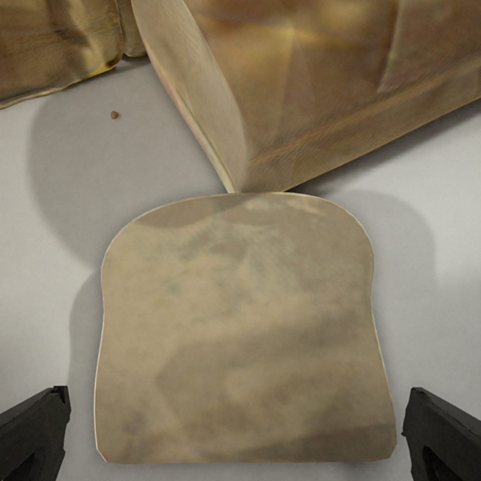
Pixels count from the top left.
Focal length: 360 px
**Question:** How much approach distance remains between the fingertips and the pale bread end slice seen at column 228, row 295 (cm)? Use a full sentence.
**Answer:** Along where the gripper points, the separation between its tips and the pale bread end slice seen at column 228, row 295 is 3.7 centimeters.

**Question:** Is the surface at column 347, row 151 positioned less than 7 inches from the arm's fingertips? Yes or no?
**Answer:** Yes.

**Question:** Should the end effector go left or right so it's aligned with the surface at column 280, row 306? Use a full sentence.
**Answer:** To bring the tool in line with the surface at column 280, row 306, nudge it right.

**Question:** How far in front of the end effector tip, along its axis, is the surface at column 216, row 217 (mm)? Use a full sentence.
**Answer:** Projected onto the approach axis, the distance from the fingertips to the surface at column 216, row 217 comes to 56 millimeters.

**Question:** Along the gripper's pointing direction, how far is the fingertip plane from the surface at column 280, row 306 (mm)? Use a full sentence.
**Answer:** The remaining forward travel before the fingers are even with the surface at column 280, row 306 is 34 millimeters.

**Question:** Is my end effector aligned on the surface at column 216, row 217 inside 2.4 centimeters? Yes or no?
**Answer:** No.

